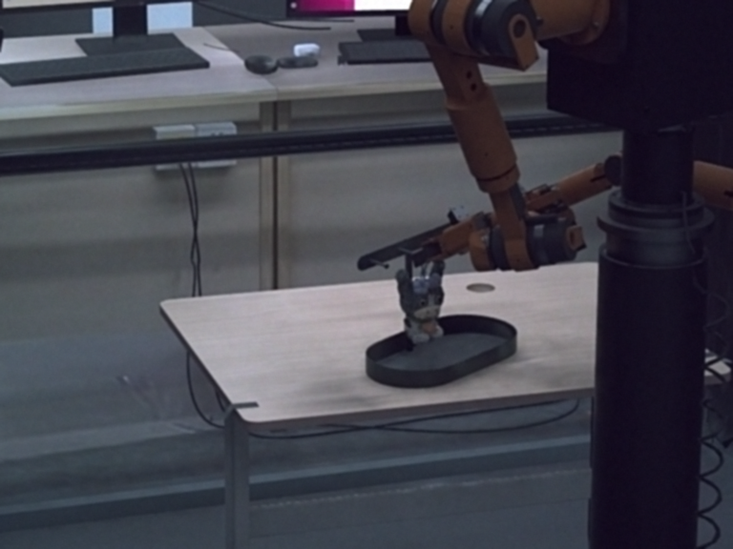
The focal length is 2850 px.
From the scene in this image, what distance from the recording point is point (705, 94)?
387.8 centimetres

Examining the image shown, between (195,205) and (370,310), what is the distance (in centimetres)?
103.2

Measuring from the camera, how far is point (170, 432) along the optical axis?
604.0 centimetres

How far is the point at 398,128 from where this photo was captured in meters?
5.551

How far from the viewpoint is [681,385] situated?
4016mm

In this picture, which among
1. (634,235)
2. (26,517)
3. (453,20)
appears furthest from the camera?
(26,517)

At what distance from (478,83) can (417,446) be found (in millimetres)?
2293

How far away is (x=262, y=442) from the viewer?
19.636 ft

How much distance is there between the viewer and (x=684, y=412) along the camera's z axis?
13.230 feet

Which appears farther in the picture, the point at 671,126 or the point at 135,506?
the point at 135,506

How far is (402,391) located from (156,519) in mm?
1287

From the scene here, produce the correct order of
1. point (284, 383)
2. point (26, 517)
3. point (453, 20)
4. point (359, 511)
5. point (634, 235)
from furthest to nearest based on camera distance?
point (26, 517)
point (359, 511)
point (284, 383)
point (634, 235)
point (453, 20)

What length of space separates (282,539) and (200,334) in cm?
92.7

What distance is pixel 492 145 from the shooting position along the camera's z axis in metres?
3.782

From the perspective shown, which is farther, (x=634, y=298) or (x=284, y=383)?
(x=284, y=383)

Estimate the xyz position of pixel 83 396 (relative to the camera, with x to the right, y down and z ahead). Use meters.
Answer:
(-0.619, 0.268, 6.238)

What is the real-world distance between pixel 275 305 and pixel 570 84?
1.076 meters

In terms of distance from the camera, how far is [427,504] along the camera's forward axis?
478.3cm

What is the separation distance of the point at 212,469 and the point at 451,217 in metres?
1.605

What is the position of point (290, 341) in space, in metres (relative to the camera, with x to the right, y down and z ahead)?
(-0.124, 0.110, 4.646)

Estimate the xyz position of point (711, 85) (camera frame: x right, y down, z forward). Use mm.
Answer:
(470, -258, 3882)

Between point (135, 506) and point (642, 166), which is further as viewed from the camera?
point (135, 506)

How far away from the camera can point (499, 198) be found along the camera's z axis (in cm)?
384.2
